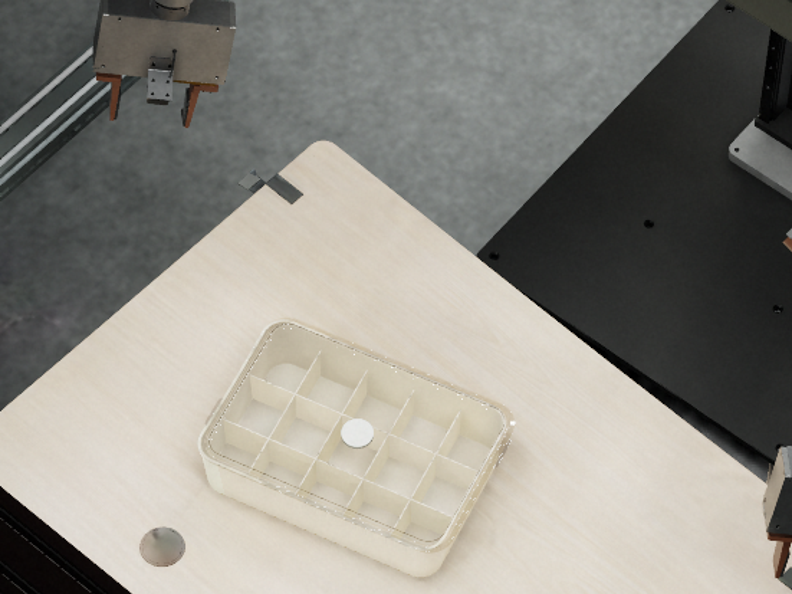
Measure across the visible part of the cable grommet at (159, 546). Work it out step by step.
Actual span ~ 5.0 cm
Edges: (139, 546), (185, 546)
Span in the image = 185 - 139 = 46 px
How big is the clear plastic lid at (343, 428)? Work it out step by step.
Actual span ~ 30.2 cm
Edges: (233, 381), (482, 487)
Span in the image = sqrt((482 - 233)**2 + (487 - 381)**2) = 271 px
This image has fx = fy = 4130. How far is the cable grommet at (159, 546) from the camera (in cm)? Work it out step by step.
Depth = focal length * actual span / span in the image = 4130 * 5.0 / 46 = 448.9 cm
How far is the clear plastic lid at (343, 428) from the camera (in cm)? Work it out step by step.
Depth = focal length * actual span / span in the image = 4130 * 30.2 / 271 = 460.2 cm
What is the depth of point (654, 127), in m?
5.122
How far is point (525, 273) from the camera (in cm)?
499.9
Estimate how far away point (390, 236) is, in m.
4.724
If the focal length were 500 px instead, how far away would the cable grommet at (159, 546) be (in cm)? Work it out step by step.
Depth = focal length * actual span / span in the image = 500 * 5.0 / 46 = 54.3 cm
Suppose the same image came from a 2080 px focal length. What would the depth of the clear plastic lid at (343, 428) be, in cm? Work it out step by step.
Depth = focal length * actual span / span in the image = 2080 * 30.2 / 271 = 231.8 cm
